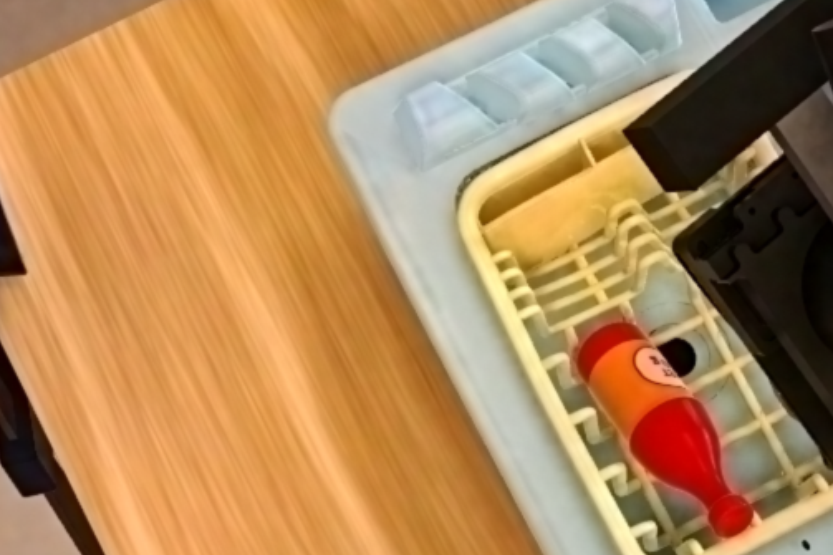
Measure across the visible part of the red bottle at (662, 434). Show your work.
True size ≈ 3.5 cm
Edges: (632, 455), (705, 407)
Size in pixels = √((705 − 632)² + (455 − 407)²) = 87 px
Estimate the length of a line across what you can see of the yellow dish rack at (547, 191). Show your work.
True size ≈ 18.6 cm
Edges: (578, 120), (793, 528)
Size in pixels = √((793 − 578)² + (528 − 120)²) = 461 px
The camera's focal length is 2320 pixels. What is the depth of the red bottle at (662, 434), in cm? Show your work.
Depth = focal length × true size ÷ size in pixels = 2320 × 3.5 ÷ 87 = 93.3 cm
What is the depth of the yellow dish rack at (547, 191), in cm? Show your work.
Depth = focal length × true size ÷ size in pixels = 2320 × 18.6 ÷ 461 = 93.6 cm
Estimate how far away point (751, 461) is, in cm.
96.5
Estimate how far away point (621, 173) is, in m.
0.952
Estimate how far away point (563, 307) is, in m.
0.964
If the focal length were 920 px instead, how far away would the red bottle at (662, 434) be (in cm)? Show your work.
Depth = focal length × true size ÷ size in pixels = 920 × 3.5 ÷ 87 = 37.0 cm
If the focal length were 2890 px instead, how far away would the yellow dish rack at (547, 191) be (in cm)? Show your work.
Depth = focal length × true size ÷ size in pixels = 2890 × 18.6 ÷ 461 = 116.6 cm
